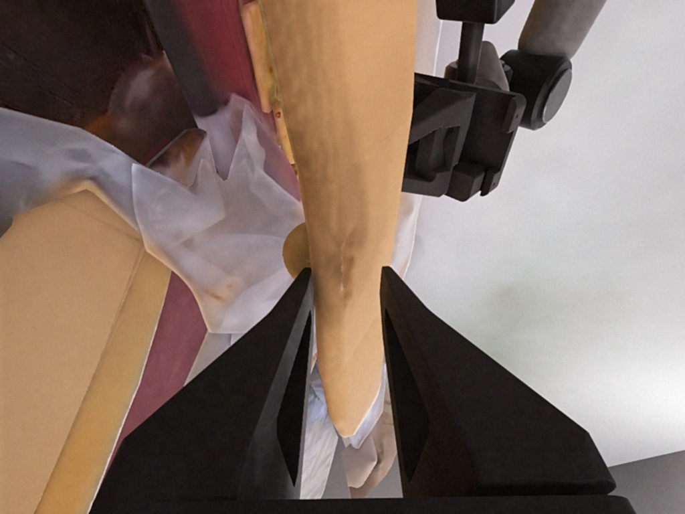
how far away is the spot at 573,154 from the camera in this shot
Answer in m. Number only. 1.098
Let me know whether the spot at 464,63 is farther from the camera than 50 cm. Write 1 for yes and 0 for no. 0
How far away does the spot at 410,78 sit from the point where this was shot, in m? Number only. 0.108
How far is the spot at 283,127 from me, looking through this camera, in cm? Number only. 47.4
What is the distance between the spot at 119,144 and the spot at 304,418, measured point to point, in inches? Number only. 43.4
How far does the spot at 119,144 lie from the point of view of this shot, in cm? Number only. 93.4
